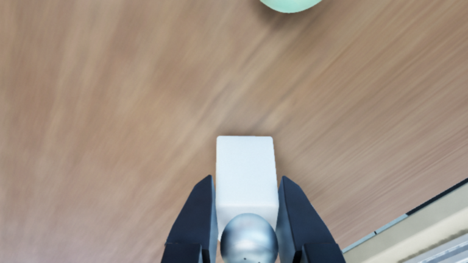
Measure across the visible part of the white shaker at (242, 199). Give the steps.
True size ≈ 2.9 cm
Endpoints: (215, 199), (278, 199)
Size in pixels = 278 - 215 = 63 px
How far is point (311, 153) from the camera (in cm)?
15.5
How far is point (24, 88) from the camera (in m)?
0.13
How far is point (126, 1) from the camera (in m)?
0.11
